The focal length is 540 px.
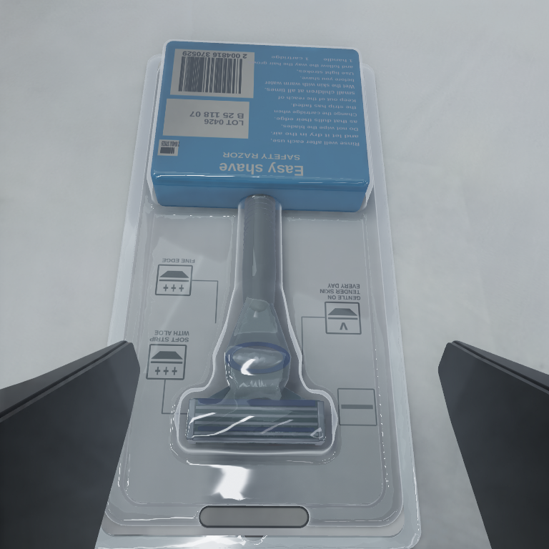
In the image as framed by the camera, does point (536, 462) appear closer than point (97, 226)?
Yes

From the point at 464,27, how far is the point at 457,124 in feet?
0.20

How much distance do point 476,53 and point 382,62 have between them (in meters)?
0.05

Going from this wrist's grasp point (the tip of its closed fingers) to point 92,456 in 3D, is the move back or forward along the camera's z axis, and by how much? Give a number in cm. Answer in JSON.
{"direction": "back", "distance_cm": 2.9}

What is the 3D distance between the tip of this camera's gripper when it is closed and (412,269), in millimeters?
90

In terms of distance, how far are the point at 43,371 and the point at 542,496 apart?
0.500ft

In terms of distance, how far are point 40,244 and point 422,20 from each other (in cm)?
20.5

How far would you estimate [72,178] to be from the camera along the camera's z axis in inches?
8.40

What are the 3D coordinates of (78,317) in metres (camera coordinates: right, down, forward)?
(-0.068, 0.015, 0.189)

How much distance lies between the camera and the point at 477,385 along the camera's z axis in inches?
4.30

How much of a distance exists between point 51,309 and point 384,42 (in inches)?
7.48

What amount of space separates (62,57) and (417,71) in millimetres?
160

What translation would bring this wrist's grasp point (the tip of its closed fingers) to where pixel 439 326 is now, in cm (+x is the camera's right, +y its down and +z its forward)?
(5.6, -0.1, 6.4)

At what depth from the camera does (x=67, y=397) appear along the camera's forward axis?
9.0 cm

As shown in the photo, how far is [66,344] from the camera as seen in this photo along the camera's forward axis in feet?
0.61

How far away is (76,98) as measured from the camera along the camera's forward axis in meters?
0.23

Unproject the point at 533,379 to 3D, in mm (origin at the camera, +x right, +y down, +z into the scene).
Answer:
(43, 18, 90)

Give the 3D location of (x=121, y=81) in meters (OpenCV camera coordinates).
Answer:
(-0.067, -0.084, 0.236)

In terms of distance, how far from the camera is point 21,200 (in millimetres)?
208

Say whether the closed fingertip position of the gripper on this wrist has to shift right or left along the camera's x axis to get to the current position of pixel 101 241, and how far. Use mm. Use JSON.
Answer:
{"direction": "left", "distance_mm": 69}

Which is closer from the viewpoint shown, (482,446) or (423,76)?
(482,446)

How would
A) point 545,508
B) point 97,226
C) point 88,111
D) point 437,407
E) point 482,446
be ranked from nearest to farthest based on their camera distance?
point 545,508 < point 482,446 < point 437,407 < point 97,226 < point 88,111

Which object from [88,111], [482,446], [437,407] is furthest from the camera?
[88,111]

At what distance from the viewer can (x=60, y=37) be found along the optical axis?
0.805ft

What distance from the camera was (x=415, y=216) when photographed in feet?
0.70

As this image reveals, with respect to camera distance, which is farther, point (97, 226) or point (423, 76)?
point (423, 76)

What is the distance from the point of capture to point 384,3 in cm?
26.7
